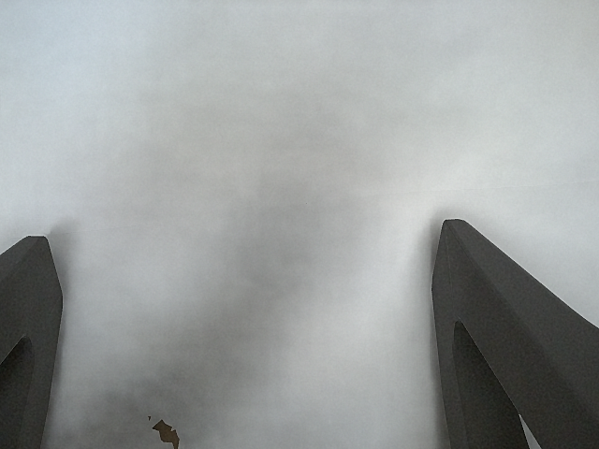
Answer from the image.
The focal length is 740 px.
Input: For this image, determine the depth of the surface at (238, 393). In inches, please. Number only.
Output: 4.5
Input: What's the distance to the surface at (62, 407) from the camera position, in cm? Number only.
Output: 11.4
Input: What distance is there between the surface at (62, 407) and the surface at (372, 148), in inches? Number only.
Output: 2.5
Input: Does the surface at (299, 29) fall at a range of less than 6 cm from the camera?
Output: no
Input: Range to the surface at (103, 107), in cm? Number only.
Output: 12.2
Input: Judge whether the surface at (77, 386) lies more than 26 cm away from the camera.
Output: no
